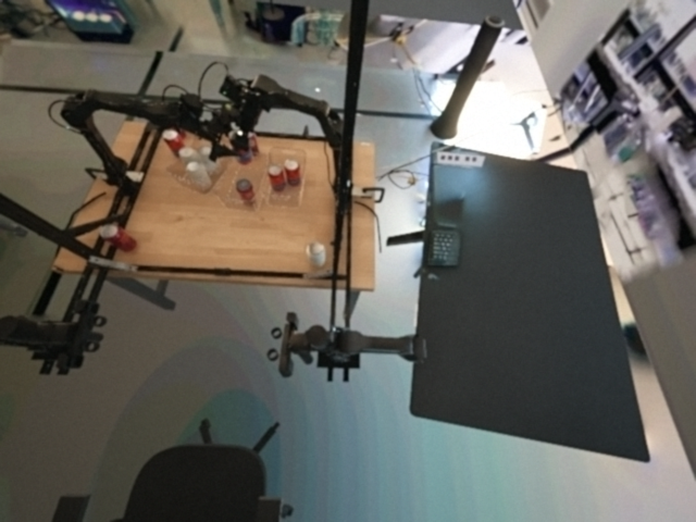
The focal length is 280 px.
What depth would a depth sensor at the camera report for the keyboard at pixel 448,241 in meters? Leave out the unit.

1.187

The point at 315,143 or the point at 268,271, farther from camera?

point at 315,143

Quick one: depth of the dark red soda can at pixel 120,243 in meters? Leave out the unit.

1.039

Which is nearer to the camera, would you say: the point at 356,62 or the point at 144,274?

point at 356,62

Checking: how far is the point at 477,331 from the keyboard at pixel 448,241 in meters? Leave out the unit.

0.369

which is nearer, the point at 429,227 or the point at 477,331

point at 477,331

